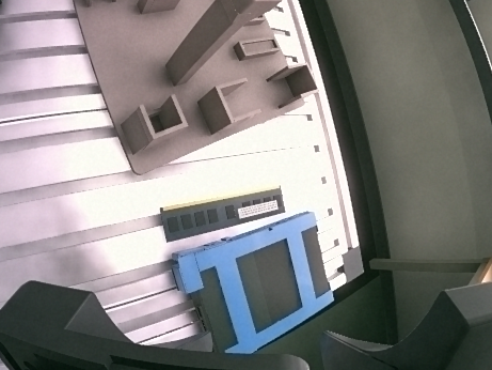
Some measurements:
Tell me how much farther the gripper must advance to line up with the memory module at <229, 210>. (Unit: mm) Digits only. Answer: 147
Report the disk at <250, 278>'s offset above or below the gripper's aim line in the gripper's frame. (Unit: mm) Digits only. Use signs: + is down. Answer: 46
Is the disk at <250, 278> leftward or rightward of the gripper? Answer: left
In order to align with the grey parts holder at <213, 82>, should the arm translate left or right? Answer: left
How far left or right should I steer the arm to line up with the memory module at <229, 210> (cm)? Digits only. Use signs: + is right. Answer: -3.4
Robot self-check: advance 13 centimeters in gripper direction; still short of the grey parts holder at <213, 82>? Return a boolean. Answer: True
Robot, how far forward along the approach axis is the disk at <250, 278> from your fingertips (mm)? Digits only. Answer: 107
